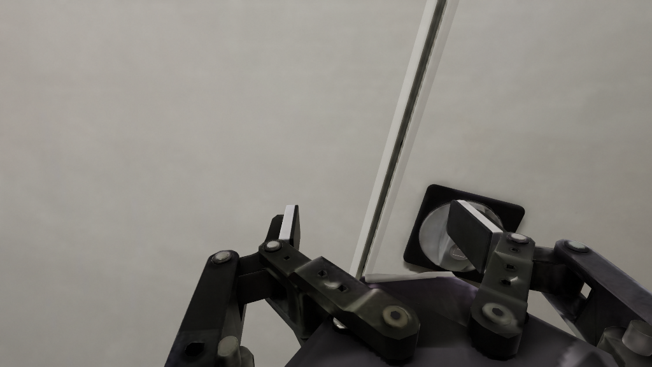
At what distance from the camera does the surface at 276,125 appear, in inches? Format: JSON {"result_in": 10.6}
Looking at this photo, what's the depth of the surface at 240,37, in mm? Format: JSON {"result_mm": 251}
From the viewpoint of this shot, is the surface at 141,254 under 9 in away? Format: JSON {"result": false}
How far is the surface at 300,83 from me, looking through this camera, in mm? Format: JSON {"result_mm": 253}
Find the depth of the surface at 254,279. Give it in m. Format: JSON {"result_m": 0.105}
